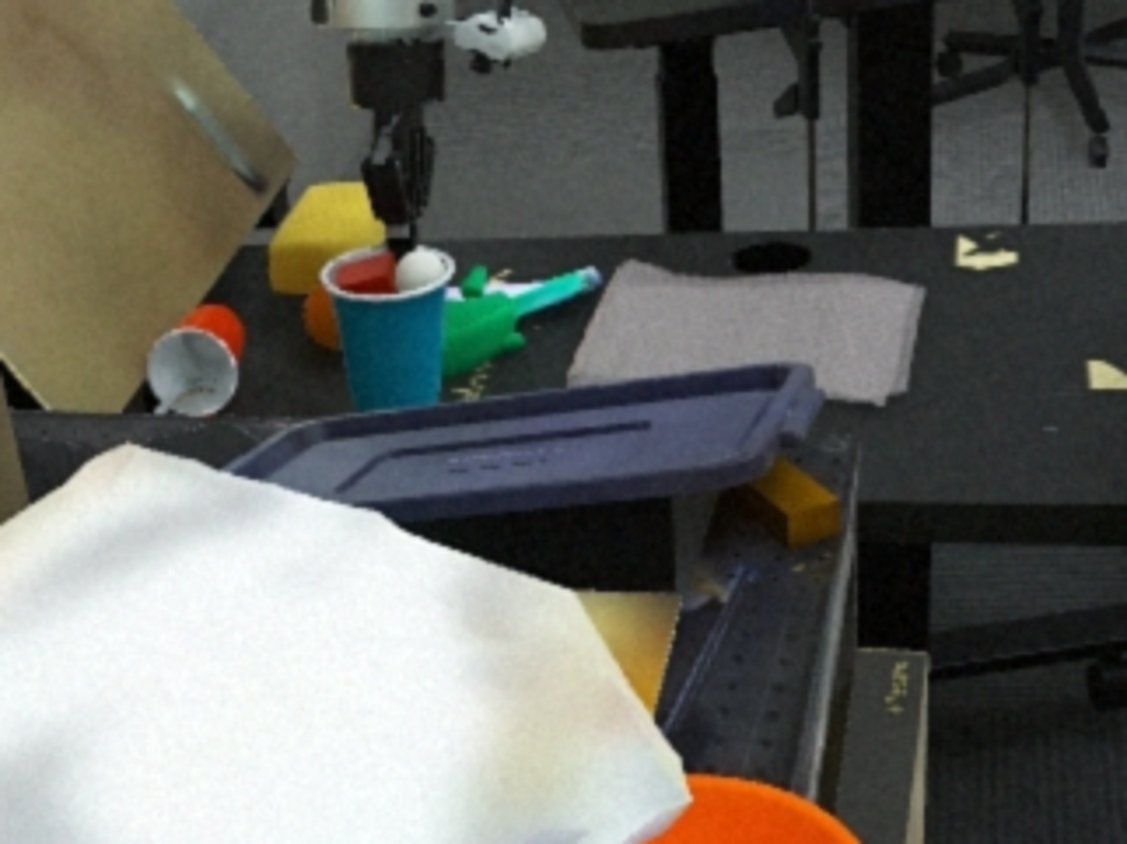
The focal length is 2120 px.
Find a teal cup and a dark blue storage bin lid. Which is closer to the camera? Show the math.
Teal cup: pixel (397, 358), depth ≈ 160.7 cm
Dark blue storage bin lid: pixel (663, 422), depth ≈ 134.2 cm
Depths: 134.2 < 160.7
Closer to the camera: dark blue storage bin lid
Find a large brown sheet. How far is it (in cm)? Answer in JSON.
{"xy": [85, 215], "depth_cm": 179.3}
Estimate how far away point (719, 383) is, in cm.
140.0
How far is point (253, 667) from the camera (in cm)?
102.0
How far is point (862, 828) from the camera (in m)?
1.302
